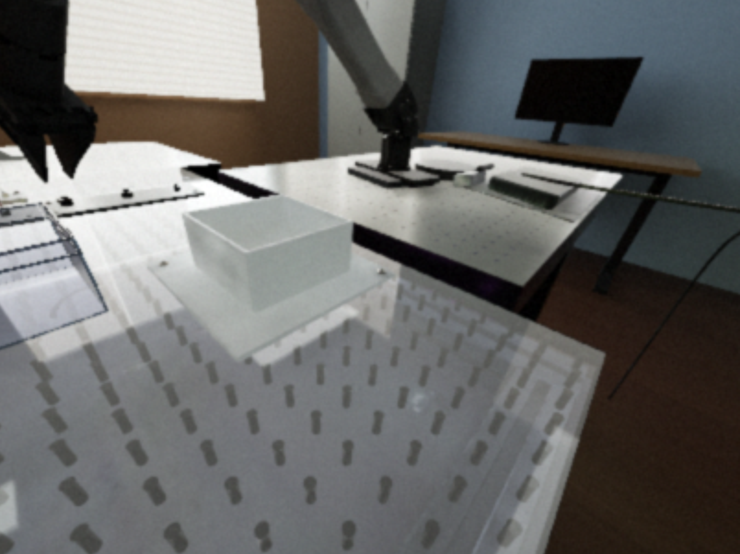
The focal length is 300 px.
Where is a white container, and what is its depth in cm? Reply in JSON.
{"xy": [273, 267], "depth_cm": 22.9}
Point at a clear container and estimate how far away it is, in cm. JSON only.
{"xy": [11, 254], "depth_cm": 18.1}
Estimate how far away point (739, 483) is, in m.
0.910
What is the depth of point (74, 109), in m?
0.355
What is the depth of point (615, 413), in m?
1.099
